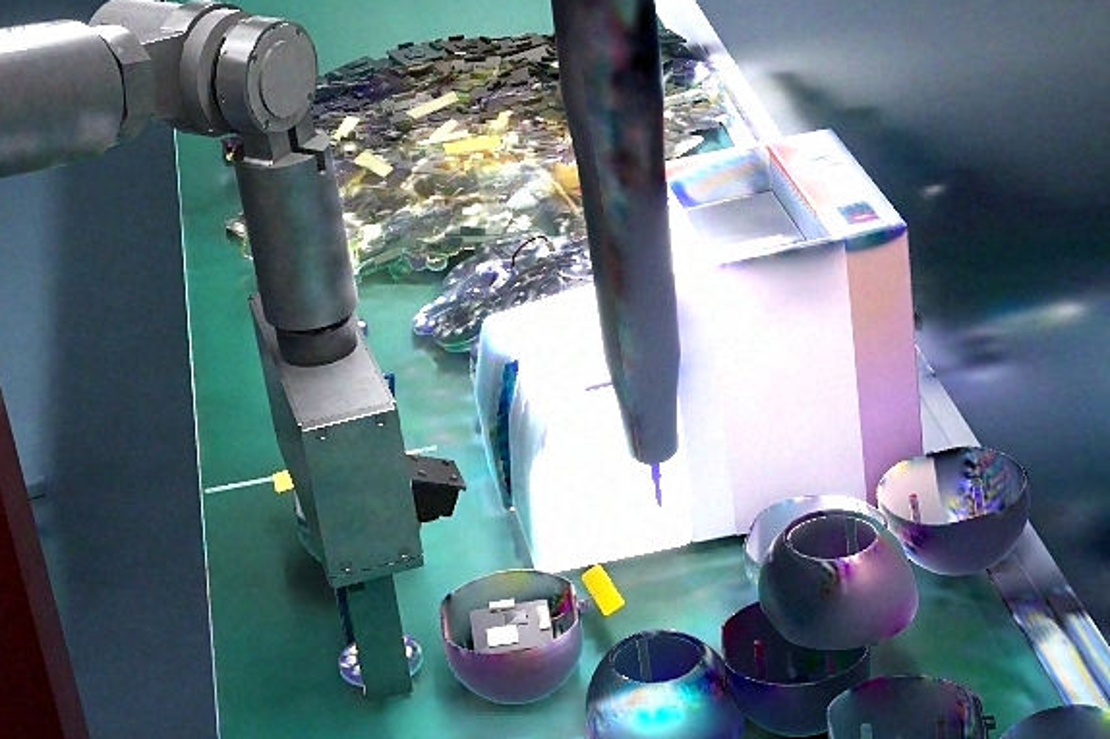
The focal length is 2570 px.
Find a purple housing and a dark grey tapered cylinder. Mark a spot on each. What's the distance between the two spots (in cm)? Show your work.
Purple housing: pixel (528, 685), depth ≈ 119.5 cm
Dark grey tapered cylinder: pixel (594, 31), depth ≈ 113.5 cm
Gap in the image plane ≈ 29.8 cm
Depth gap = 119.5 − 113.5 = 6.0 cm
Total distance = √(gap in the image plane² + depth gap²) = √(29.8² + 6.0²) = 30.4 cm
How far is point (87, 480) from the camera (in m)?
3.110
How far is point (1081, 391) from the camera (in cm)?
139.7
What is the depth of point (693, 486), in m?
1.285
